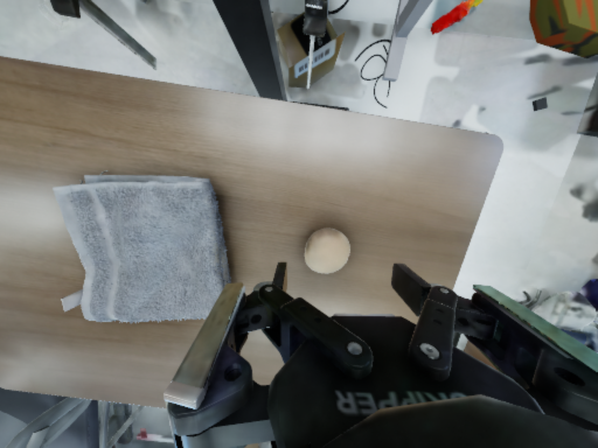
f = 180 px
(1) So which is further, the spot at <356, 1> or the spot at <429, 181>?
[A] the spot at <429, 181>
[B] the spot at <356, 1>
Solution: B
(2) Ranking the spot at <447, 5> and the spot at <75, 225> by distance from the camera, which comes out farther?
[A] the spot at <447, 5>
[B] the spot at <75, 225>
Solution: A
(3) the camera and the tan ball located at <318, 249> more than 10 cm apart?
[A] Yes
[B] No
Solution: A
